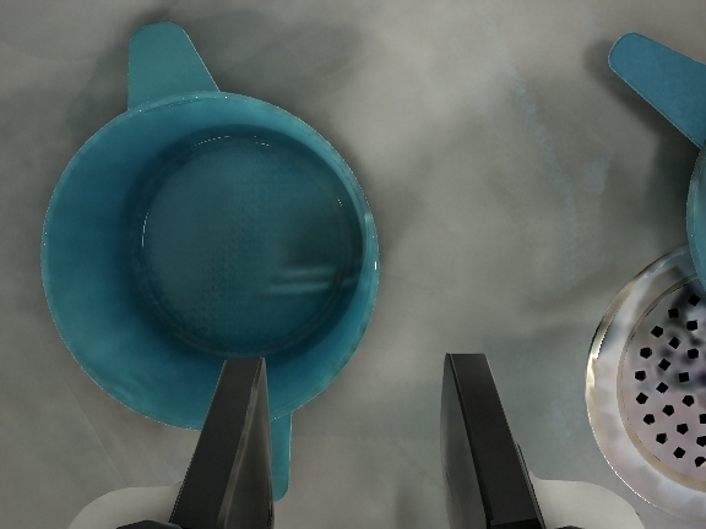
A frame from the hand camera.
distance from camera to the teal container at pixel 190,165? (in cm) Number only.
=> 22
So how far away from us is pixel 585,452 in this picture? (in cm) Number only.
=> 23
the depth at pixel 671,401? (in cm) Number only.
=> 23
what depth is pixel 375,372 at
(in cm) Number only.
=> 23
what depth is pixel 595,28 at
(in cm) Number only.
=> 21
